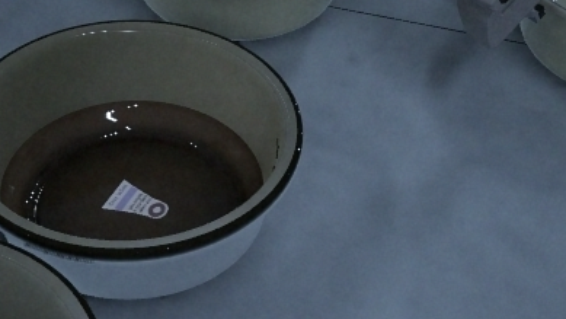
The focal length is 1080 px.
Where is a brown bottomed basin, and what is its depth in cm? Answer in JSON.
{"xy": [149, 127], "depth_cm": 124.7}
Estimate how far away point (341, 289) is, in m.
1.110
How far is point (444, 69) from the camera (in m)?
1.350
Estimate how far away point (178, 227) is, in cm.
115.4
